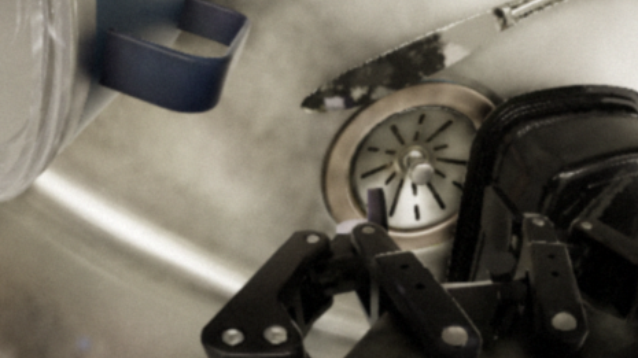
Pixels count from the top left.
### What's the z-distance of the knife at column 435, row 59 from the camera in mm?
168 mm

### Approach-axis distance from fingertips to the surface at column 572, row 4, please. Give it in mm.
25 mm

### quick check: the surface at column 480, row 248 left or right of the tool tip
right

